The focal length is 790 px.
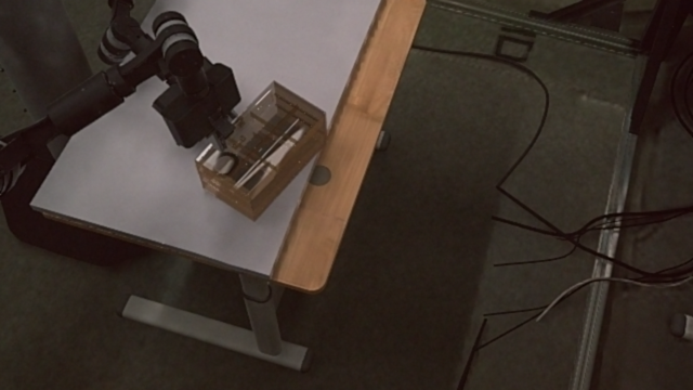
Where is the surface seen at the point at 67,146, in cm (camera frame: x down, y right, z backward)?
(-9.9, -57.2, -161.4)

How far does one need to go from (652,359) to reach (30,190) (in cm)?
173.2

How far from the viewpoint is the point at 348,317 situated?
2.05m

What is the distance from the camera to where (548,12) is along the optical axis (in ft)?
8.60

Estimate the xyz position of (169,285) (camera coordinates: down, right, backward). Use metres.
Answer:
(0.242, -0.473, -2.103)

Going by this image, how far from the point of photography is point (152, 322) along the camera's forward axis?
201.4cm

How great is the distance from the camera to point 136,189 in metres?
1.56

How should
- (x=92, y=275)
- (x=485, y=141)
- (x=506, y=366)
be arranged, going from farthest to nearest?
(x=485, y=141) > (x=92, y=275) > (x=506, y=366)

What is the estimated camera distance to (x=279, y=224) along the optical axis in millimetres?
1516

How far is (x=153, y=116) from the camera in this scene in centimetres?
165.4

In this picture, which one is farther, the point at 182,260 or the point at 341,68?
the point at 182,260

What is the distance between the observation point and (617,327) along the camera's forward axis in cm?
203.5

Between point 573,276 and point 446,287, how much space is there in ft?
1.13

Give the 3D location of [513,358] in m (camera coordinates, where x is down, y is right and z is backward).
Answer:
(0.413, 0.424, -1.993)

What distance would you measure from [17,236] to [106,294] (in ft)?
0.99

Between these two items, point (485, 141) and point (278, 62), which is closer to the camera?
point (278, 62)

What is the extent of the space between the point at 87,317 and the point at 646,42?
184.6cm

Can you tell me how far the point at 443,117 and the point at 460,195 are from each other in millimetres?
280

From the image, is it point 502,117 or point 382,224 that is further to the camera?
point 502,117

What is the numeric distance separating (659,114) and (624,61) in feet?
0.73

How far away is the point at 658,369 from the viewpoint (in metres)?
1.98

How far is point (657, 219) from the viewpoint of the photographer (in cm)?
220.4

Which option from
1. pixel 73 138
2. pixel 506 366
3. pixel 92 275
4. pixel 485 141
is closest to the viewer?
pixel 73 138
